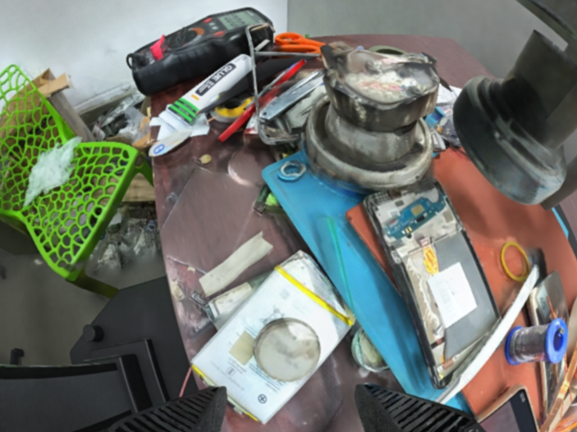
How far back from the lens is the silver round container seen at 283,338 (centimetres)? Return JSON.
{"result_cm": 13.8}
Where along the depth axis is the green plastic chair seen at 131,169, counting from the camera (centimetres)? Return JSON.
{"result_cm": 64.0}
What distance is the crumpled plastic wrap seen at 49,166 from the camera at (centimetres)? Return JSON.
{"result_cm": 58.4}
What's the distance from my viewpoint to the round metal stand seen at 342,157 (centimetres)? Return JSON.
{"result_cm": 18.3}
